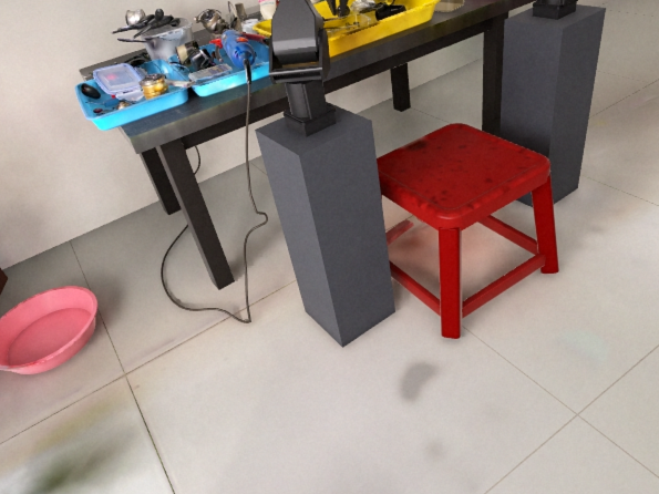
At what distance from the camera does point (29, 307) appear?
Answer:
Roughly 125.2 centimeters.
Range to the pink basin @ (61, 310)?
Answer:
127.4 centimeters, roughly.
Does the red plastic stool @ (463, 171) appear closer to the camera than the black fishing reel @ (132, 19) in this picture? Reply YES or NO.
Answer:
YES
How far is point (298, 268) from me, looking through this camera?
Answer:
About 102.6 centimeters.
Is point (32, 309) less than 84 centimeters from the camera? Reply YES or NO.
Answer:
NO
